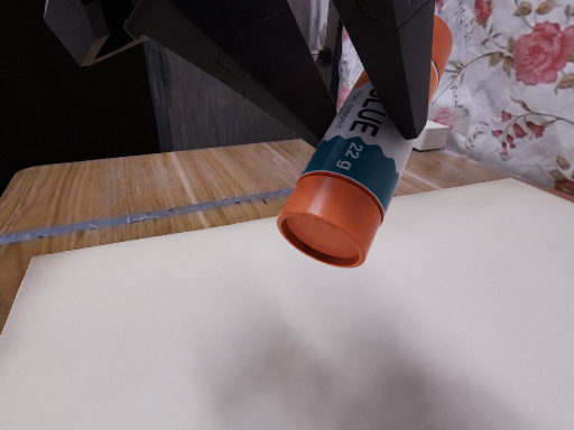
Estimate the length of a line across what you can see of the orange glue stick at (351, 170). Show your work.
Physical size ≈ 2.6 cm
Edge pixels: (315, 151), (393, 194)
Size in the image = √((393 - 315)² + (194 - 151)²) = 89 px
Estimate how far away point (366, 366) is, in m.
0.20
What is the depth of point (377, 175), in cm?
8.7
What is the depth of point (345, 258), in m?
0.10
